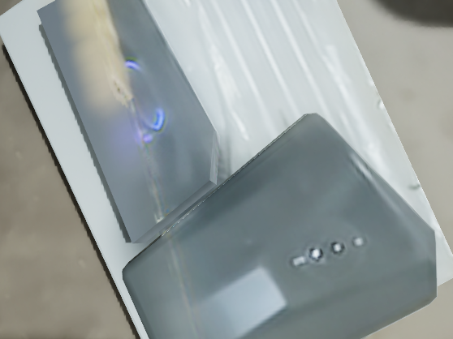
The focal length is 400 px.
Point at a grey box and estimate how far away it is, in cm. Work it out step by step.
Position in the image: (320, 278)
Endpoints: (142, 324), (398, 193)
Apparent span = √((398 - 142)² + (324 - 193)²) = 288 px
Real span ≈ 18.9 cm
Depth = focal length × real span / apparent span = 400 × 18.9 / 288 = 26.2 cm
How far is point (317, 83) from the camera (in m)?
0.330
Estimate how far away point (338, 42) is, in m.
0.327
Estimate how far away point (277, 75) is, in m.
0.339
